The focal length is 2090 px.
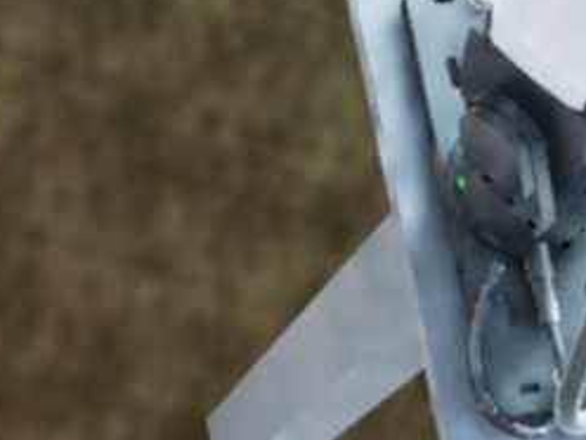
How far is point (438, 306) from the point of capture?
91.8cm

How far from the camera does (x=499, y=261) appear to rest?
0.919m

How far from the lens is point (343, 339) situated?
1.130m

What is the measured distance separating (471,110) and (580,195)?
6.9 centimetres

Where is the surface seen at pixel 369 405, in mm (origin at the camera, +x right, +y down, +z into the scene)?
(46, 112, 1267)

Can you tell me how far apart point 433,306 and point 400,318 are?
106 millimetres

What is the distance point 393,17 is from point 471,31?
0.492 feet

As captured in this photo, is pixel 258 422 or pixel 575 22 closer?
pixel 575 22

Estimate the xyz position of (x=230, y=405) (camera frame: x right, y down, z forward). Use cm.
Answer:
(-4.3, 12.8, 144.0)

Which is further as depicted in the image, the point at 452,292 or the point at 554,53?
the point at 452,292

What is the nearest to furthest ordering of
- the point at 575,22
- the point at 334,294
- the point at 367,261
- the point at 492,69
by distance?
the point at 575,22
the point at 492,69
the point at 367,261
the point at 334,294

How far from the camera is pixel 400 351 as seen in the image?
110.0 cm

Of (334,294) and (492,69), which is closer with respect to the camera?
(492,69)

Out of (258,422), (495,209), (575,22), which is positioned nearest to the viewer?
(575,22)

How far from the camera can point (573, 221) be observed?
879mm

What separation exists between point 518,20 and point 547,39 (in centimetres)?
1.3

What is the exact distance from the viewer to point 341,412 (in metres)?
1.274

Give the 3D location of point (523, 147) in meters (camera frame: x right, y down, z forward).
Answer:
(0.087, -0.027, 0.808)

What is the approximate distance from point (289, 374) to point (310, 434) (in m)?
0.090

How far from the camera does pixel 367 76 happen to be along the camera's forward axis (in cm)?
94.8

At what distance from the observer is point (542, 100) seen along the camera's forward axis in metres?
0.801

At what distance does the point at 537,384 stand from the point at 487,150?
135mm

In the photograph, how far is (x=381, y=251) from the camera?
104.0 cm
